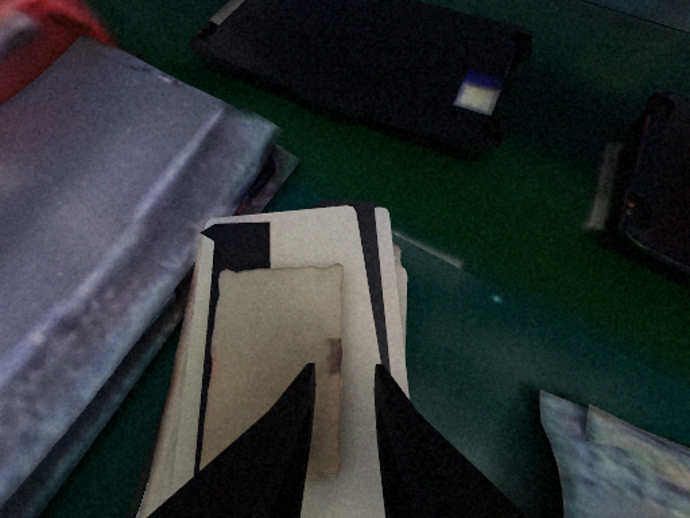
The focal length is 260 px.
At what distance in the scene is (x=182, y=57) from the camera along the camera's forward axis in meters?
0.309

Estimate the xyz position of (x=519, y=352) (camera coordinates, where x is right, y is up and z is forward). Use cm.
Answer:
(13.2, -7.1, 19.6)

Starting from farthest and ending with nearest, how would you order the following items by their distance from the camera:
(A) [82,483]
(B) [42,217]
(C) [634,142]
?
(C) [634,142] → (B) [42,217] → (A) [82,483]

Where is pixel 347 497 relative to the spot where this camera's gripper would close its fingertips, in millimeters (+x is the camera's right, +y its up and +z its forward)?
(1, -71, 23)

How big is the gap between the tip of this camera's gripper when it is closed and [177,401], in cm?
10.8

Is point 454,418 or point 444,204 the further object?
point 444,204

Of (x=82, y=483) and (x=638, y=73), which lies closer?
(x=82, y=483)

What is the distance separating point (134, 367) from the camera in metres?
0.182

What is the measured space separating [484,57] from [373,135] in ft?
0.479

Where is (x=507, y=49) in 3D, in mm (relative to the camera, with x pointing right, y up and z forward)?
(175, 226, 279)

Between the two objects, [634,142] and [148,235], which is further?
[634,142]

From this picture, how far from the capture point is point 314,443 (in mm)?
130

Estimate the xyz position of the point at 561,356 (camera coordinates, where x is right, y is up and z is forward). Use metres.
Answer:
(0.163, -0.074, 0.195)

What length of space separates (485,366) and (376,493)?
0.116m

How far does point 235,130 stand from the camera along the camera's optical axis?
8.18 inches

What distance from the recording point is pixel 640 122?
0.866ft

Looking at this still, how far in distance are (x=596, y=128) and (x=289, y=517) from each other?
1.335 feet

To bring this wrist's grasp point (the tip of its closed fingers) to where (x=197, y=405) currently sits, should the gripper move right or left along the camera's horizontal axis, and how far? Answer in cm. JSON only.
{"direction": "left", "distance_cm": 8.1}

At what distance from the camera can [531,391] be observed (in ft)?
0.614

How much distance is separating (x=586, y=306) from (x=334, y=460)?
22.4 cm

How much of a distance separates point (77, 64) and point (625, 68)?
59.0 cm

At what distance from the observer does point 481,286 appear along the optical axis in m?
0.214

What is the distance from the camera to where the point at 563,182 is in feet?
0.823

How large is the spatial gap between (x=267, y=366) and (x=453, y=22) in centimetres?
40.2

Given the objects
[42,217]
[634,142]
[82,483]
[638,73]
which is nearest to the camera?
[82,483]

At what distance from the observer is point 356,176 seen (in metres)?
0.251

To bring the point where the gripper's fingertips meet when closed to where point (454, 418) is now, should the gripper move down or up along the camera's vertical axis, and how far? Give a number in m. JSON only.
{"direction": "down", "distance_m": 0.064}
